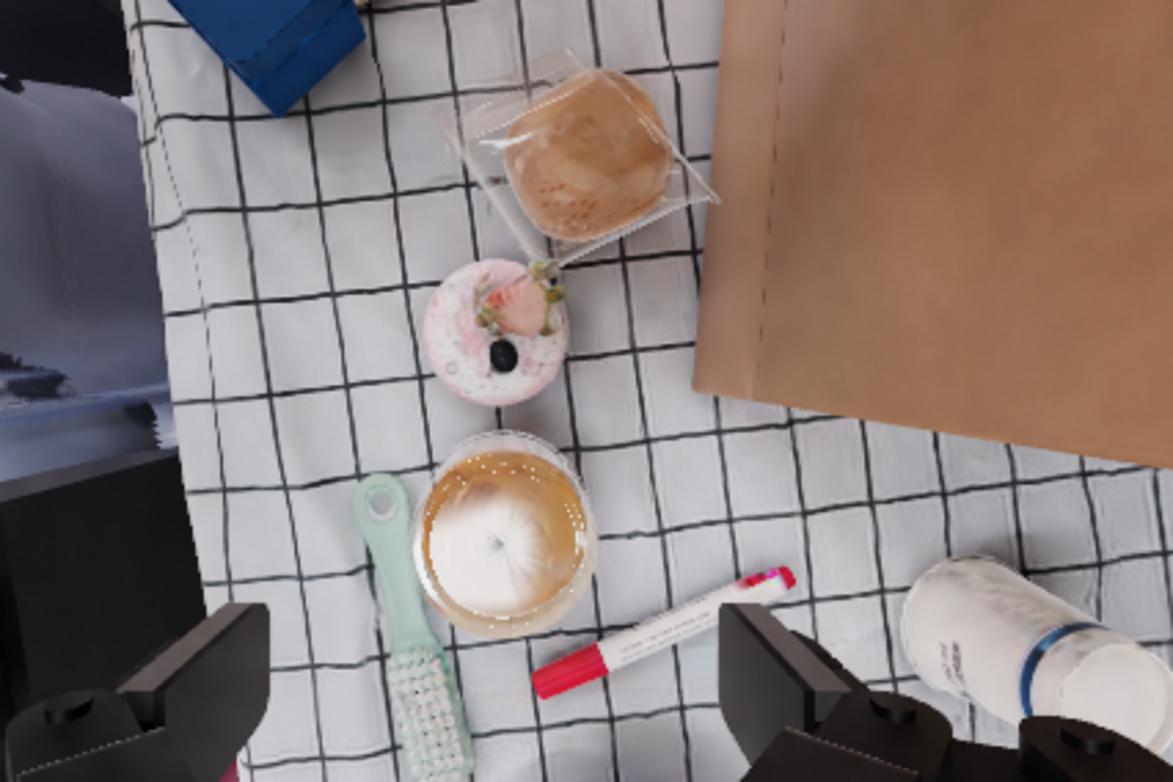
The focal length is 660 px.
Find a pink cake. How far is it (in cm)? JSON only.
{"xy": [480, 353], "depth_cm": 30.3}
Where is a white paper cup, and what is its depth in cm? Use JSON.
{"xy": [976, 620], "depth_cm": 30.8}
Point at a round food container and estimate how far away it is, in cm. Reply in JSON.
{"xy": [519, 502], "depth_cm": 28.0}
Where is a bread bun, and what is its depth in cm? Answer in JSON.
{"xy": [587, 139], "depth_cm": 29.4}
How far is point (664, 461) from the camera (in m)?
0.346
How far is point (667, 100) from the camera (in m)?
0.344
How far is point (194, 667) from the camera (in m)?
0.096
